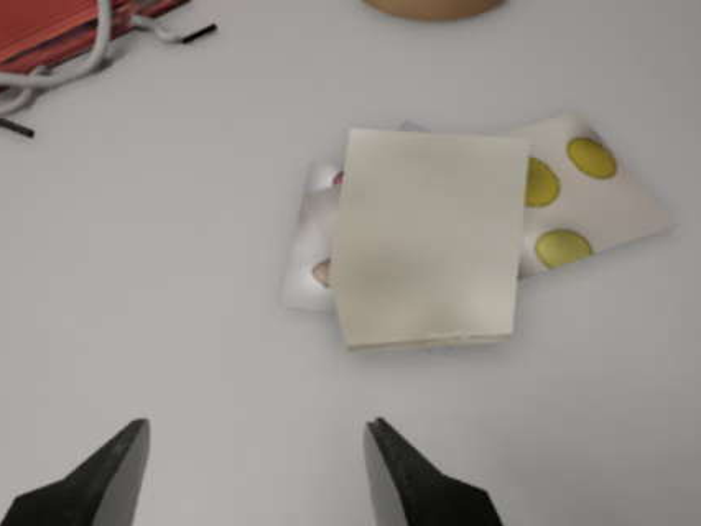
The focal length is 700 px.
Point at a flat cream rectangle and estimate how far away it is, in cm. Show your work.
Pixel: (415, 207)
Edge pixels: (334, 239), (519, 250)
Span in the image = sqrt((519 - 334)^2 + (250 - 239)^2) = 185 px
Physical span ≈ 7.1 cm
Distance = focal length * physical span / span in the image = 700 * 7.1 / 185 = 26.9 cm
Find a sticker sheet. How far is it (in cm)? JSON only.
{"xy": [308, 272], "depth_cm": 28.1}
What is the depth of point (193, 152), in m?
0.327
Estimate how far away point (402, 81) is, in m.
0.347
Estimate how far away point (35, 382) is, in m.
0.265
